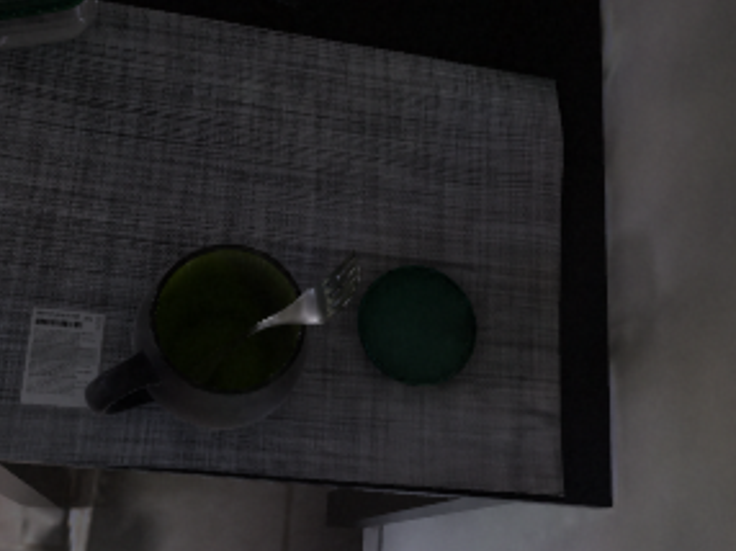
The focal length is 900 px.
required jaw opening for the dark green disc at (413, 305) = 0.09 metres.
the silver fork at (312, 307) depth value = 0.50 metres.
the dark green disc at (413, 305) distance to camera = 0.64 metres.
